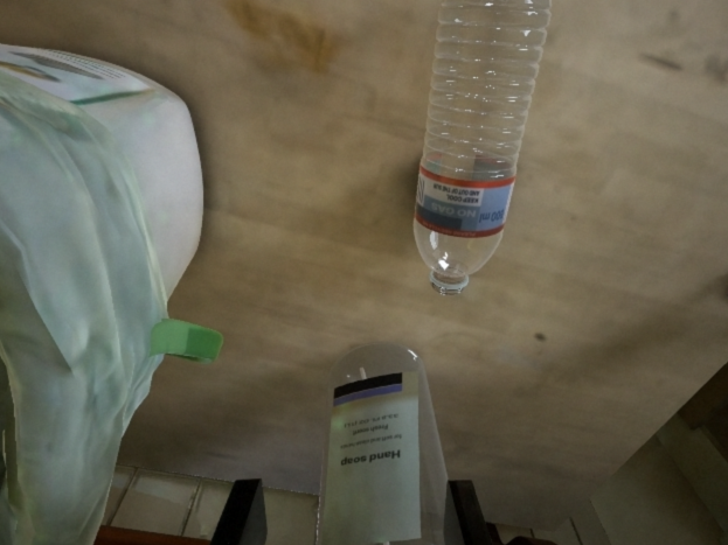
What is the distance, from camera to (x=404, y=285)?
35.1 cm

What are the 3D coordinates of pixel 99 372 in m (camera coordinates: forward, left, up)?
(0.121, 0.077, -0.029)

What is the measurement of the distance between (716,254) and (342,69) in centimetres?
33.1

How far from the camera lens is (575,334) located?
0.380 meters

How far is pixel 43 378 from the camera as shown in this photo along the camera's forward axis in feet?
0.340

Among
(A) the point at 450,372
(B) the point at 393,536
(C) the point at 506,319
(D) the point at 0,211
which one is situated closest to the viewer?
(D) the point at 0,211

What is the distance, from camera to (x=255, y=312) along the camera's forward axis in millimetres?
365

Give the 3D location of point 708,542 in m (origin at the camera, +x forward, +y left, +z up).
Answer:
(0.655, -0.548, -0.429)

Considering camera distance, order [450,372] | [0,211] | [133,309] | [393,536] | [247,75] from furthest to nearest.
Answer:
[450,372]
[247,75]
[393,536]
[133,309]
[0,211]

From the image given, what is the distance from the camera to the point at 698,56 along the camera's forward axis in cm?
26.2

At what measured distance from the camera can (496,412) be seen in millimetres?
435

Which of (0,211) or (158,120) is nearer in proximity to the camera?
(0,211)

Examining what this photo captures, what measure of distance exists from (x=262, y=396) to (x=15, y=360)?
1.098 feet

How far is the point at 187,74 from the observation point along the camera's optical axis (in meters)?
0.266

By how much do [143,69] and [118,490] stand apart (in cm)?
45.9

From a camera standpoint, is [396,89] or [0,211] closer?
[0,211]

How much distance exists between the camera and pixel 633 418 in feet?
1.450

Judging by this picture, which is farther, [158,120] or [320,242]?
[320,242]

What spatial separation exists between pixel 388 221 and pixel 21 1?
0.860ft

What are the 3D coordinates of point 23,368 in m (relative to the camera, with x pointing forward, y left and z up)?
(0.103, 0.085, -0.024)

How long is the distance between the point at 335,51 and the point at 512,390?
0.346 m

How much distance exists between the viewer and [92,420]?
126 mm

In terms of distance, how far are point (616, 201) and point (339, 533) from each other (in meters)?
0.301
